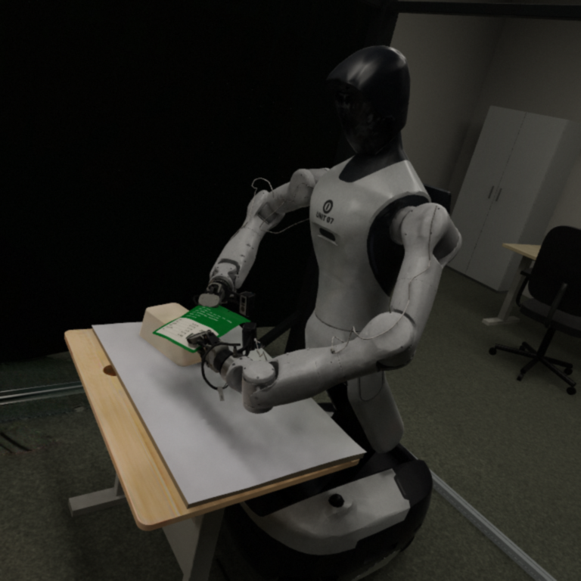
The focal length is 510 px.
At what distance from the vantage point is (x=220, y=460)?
1.192 m

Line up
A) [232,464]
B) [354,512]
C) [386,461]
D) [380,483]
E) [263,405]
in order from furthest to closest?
[386,461] → [380,483] → [354,512] → [232,464] → [263,405]

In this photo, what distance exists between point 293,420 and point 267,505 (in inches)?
17.92

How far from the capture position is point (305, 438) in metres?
1.343

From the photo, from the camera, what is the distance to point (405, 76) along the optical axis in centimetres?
121.5

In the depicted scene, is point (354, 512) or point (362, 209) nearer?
point (362, 209)

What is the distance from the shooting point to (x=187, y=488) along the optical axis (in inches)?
42.89

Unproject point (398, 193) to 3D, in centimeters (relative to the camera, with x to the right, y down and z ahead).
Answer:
(26.4, -23.8, 124.7)

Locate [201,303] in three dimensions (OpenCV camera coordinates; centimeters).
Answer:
(-25.5, 3.8, 146.1)

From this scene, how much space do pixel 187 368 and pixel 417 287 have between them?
0.754 metres

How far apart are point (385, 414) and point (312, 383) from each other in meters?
0.656

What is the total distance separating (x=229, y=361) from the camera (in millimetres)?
1176

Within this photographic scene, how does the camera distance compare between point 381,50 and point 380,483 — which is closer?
point 381,50

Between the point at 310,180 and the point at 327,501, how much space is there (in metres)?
0.978

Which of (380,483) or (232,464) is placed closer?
(232,464)

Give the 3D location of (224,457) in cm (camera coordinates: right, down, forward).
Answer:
(-15.7, 39.5, 120.5)

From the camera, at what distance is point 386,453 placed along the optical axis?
6.793 ft

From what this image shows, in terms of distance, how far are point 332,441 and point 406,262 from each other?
52.7 centimetres

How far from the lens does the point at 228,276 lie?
5.321ft

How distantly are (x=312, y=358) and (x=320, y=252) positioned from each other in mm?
414

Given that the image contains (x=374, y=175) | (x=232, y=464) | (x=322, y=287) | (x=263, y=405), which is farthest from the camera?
(x=322, y=287)

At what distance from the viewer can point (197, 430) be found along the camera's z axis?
1.270 metres

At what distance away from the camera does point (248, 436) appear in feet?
4.257
